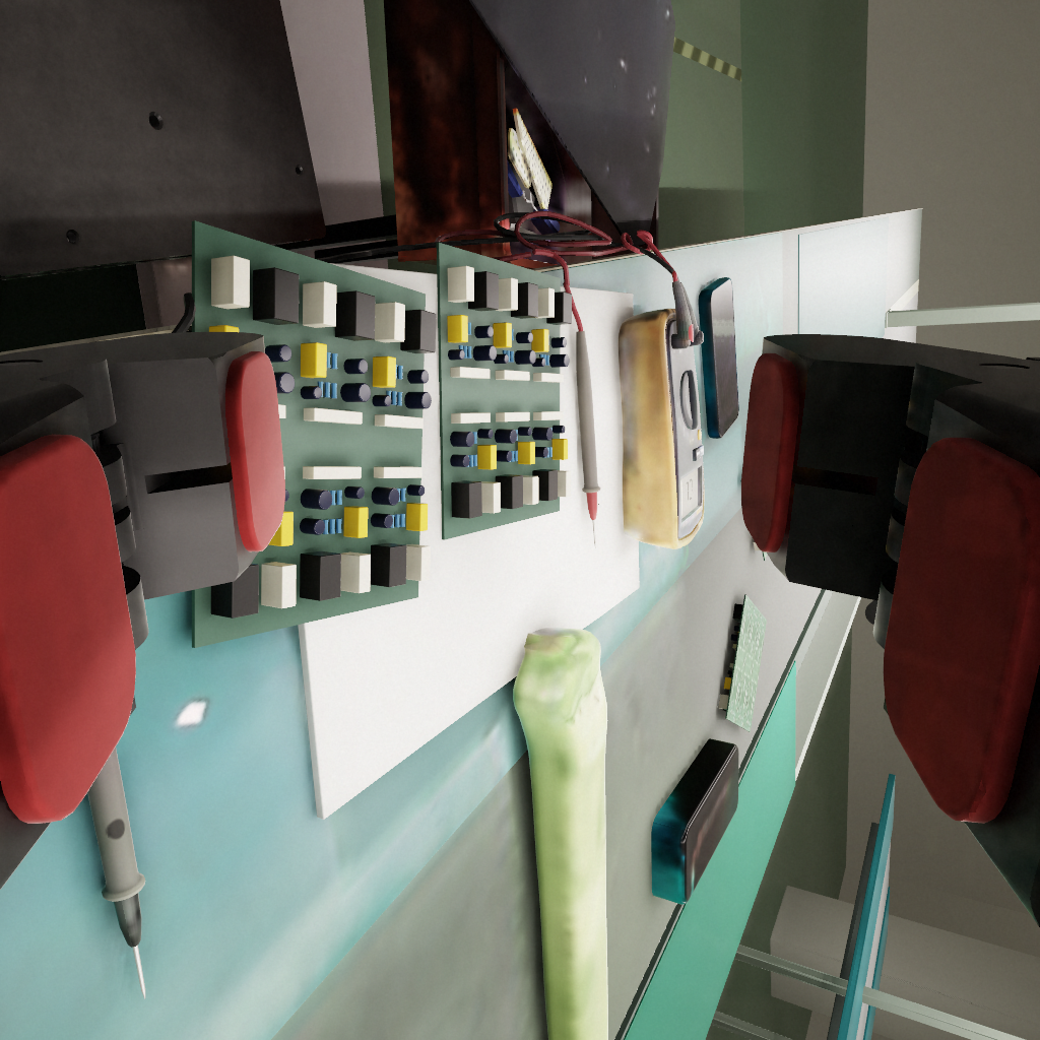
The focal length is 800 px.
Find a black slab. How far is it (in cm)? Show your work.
Location: (711, 320)
Edges: (714, 281), (723, 435)
Apparent size = sqrt((723 - 714)^2 + (435 - 281)^2) = 154 px
Real size: about 15.0 cm
Depth = focal length * real size / apparent size = 800 * 15.0 / 154 = 77.9 cm
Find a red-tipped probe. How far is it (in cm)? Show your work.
Location: (587, 395)
Edges: (583, 331), (594, 545)
Apparent size = sqrt((594 - 583)^2 + (545 - 331)^2) = 214 px
Real size: about 14.6 cm
Depth = focal length * real size / apparent size = 800 * 14.6 / 214 = 54.6 cm
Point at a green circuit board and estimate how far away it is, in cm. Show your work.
Location: (516, 341)
Edges: (504, 262), (504, 525)
Apparent size = 525 - 262 = 263 px
Real size: about 14.6 cm
Depth = focal length * real size / apparent size = 800 * 14.6 / 263 = 44.4 cm
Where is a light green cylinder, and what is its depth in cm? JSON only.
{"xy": [565, 814], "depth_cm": 49.5}
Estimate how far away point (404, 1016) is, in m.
0.419
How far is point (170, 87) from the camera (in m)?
0.612
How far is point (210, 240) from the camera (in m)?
0.273
